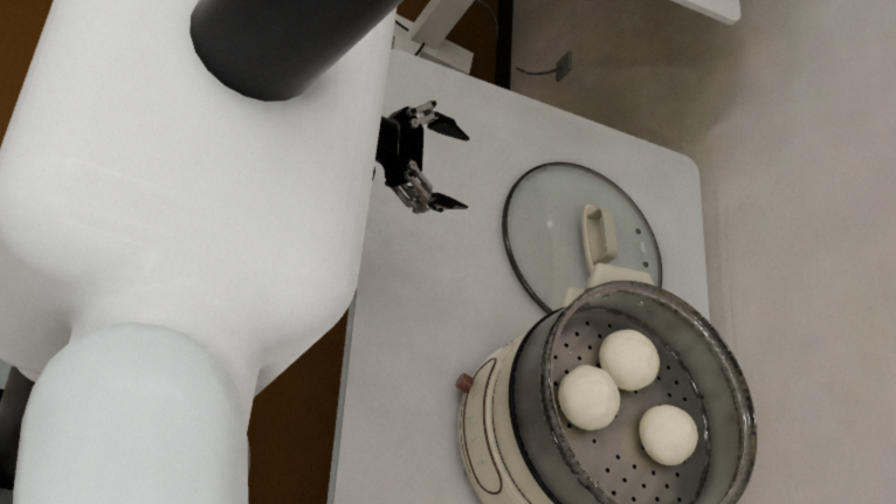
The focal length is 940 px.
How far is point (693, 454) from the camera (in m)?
1.17
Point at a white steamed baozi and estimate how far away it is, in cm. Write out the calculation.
Location: (669, 428)
Opposite edges: (669, 405), (669, 465)
Size in the image = 465 − 405 = 60 px
Physical size ≈ 7.1 cm
Distance = focal length × physical size ÷ size in the image = 940 × 7.1 ÷ 60 = 111.2 cm
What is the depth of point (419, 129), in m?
1.08
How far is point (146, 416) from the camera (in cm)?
42.3
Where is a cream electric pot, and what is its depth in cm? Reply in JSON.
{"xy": [512, 485], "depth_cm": 112.3}
